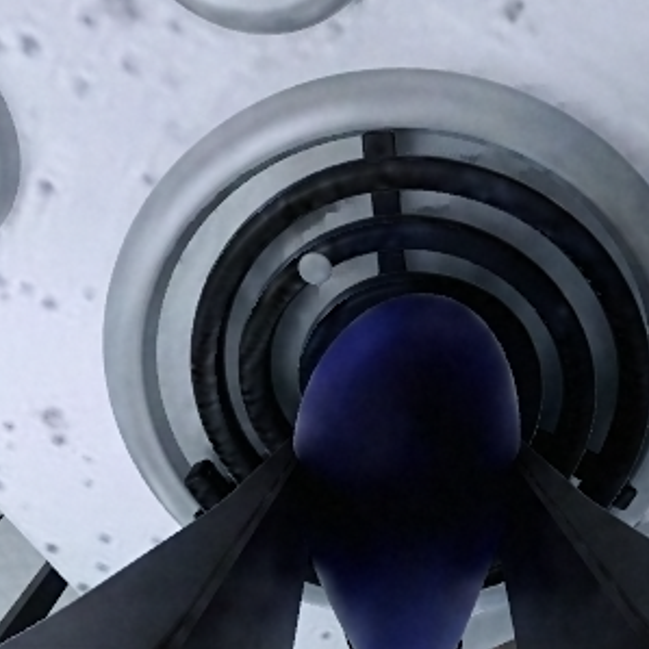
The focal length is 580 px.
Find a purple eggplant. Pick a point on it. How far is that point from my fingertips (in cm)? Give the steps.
Where the fingertips would meet: pixel (398, 438), depth: about 11.5 cm
Purple eggplant: pixel (409, 582), depth: about 8.6 cm
Forward = object depth - fingertip depth = 8.6 - 11.5 = -2.9 cm
Right of the fingertips: about 0.2 cm
Down from the fingertips: about 1.2 cm
Total distance = sqrt(forward^2 + right^2 + down^2) = sqrt((-2.9)^2 + 0.2^2 + 1.2^2) = 3.1 cm
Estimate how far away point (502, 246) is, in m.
0.109
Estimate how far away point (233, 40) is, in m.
0.117
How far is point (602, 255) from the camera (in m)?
0.108
